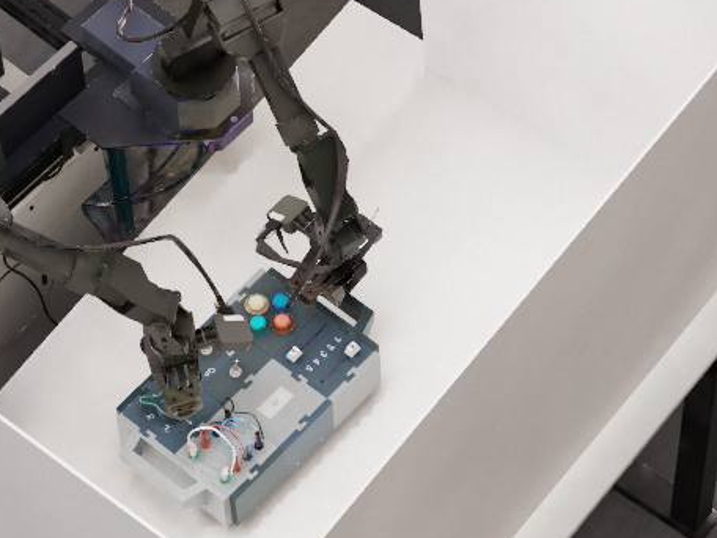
Tell me how far into the scene the spot at pixel (241, 213) sits, measured from the camera. Use meters. Tell me briefly. Answer: Depth: 4.76 meters.
the depth at the spot at pixel (180, 49)? Use meters. Tell me briefly. Answer: I'd say 4.57 meters.
Please tell me the depth of the spot at pixel (62, 378) as seen from the camera. Use meters. Tell me briefly. Answer: 4.61 meters, roughly.
i need the depth for the spot at pixel (349, 14)
Use meters. Tell me briefly. Answer: Its depth is about 4.94 meters.
